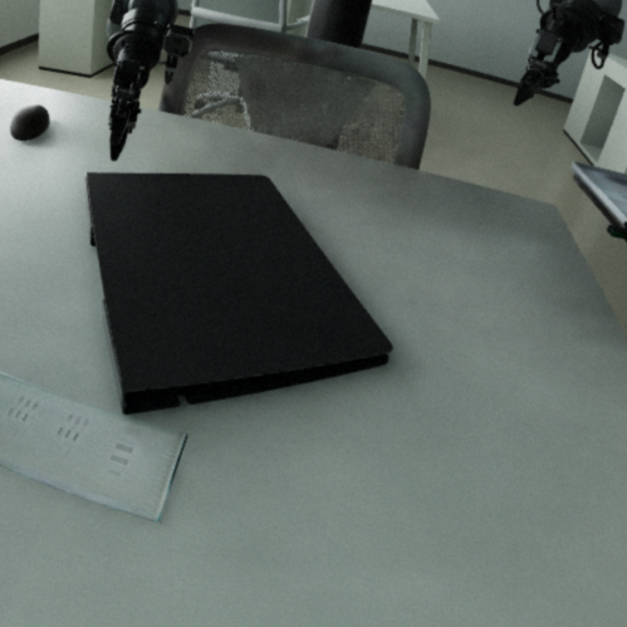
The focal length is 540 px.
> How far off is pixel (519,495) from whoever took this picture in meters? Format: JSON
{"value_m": 0.391}
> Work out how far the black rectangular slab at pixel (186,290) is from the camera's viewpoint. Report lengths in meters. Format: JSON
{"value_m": 0.465}
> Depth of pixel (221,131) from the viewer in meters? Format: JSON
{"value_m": 0.799}
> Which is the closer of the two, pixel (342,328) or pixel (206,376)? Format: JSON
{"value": "pixel (206,376)"}
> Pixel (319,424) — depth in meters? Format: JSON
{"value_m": 0.418}
